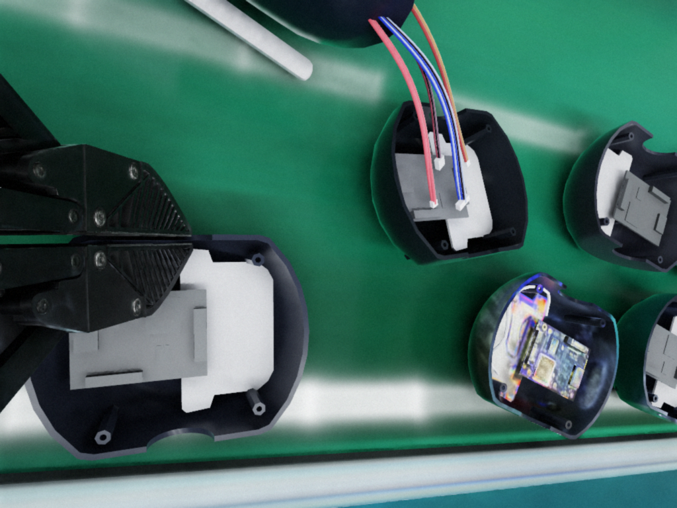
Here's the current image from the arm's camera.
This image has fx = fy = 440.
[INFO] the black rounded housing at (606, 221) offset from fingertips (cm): right 25.4, up 1.3, forward 13.0
